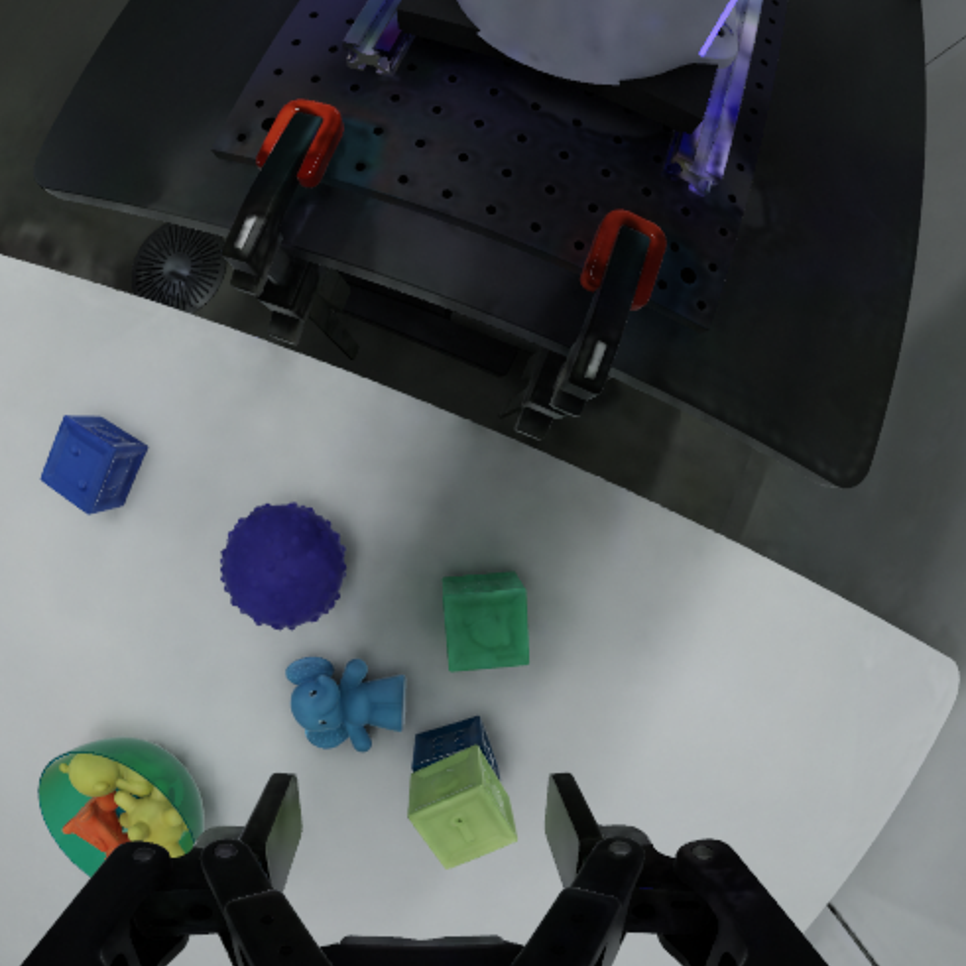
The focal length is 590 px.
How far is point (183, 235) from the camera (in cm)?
109.6
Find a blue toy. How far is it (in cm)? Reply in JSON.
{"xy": [362, 703], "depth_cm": 41.5}
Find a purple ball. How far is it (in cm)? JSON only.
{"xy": [268, 553], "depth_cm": 34.6}
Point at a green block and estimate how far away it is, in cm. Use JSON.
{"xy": [477, 638], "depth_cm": 37.8}
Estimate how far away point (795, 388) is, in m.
0.301
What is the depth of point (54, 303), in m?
0.406
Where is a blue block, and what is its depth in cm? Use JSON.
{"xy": [79, 461], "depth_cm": 37.2}
